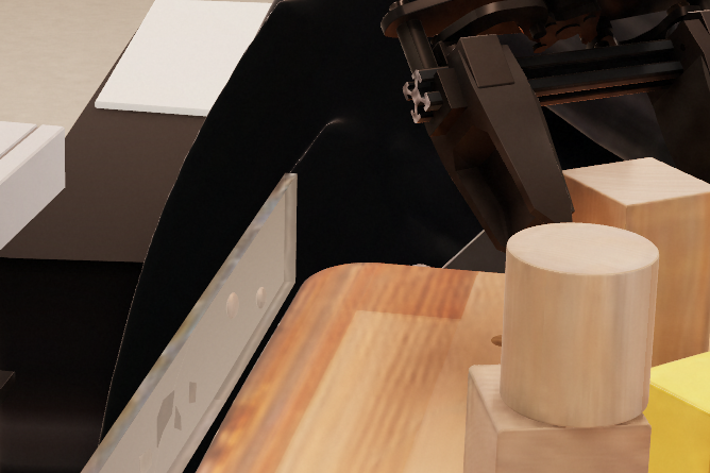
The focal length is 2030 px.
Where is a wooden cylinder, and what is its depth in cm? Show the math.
Location: (571, 319)
Endpoints: (574, 427), (584, 223)
Apparent size = √((584 − 574)² + (427 − 223)²) = 204 px
True size ≈ 3.9 cm
Depth = focal length × true size ÷ apparent size = 2030 × 3.9 ÷ 204 = 38.8 cm
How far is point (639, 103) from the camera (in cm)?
67.4
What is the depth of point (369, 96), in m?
0.69
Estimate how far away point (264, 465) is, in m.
0.48
